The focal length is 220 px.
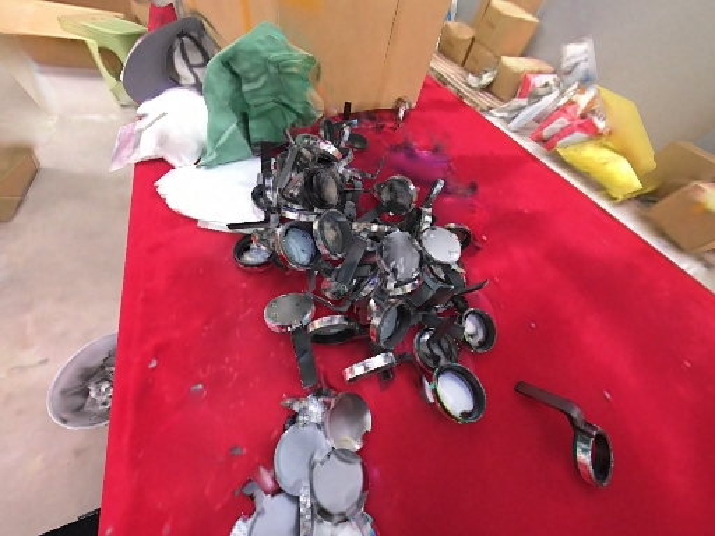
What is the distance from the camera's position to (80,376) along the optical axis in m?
0.651

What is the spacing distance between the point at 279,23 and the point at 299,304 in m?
0.597

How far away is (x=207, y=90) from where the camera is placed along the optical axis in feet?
1.361

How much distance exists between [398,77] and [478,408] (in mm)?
977

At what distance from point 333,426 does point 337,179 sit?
1.073 ft

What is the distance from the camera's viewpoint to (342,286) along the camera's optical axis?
0.305 m

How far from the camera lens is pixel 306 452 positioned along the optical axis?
234mm

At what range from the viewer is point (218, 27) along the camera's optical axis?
2.013 ft

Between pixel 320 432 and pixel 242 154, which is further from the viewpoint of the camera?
pixel 242 154

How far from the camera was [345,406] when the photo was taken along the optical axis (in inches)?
10.59

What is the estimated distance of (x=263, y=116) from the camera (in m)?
0.471

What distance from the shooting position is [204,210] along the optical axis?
38.7cm

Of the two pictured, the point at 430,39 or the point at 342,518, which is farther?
the point at 430,39

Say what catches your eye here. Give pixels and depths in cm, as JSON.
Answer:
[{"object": "green bag", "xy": [242, 76], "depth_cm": 38.5}, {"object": "metal lid", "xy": [344, 411], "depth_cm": 26.6}, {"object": "crumpled white bag", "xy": [176, 130], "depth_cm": 45.1}, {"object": "grey cap", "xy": [173, 66], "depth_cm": 59.1}]

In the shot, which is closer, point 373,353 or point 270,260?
point 373,353

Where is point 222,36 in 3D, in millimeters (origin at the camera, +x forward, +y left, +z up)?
(622, 389, 668)

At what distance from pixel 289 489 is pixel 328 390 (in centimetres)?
9.5

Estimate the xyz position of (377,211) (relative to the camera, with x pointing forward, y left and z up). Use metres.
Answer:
(0.429, -0.040, 0.113)
